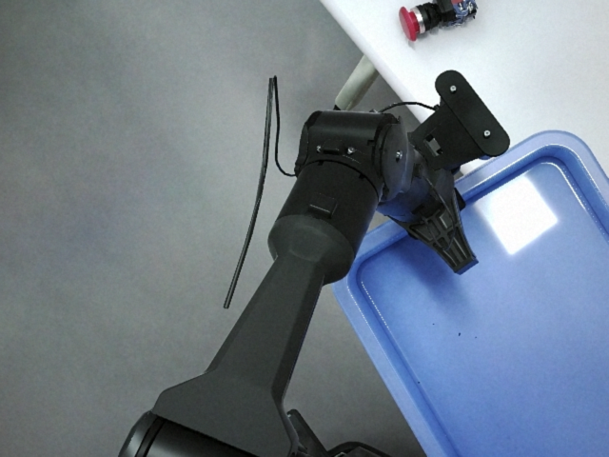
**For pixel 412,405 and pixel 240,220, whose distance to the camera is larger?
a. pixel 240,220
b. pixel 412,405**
a

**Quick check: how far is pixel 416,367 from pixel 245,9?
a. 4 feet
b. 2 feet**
a

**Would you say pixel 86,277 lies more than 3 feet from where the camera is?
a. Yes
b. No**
a

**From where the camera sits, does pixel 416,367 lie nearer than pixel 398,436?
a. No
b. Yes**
b

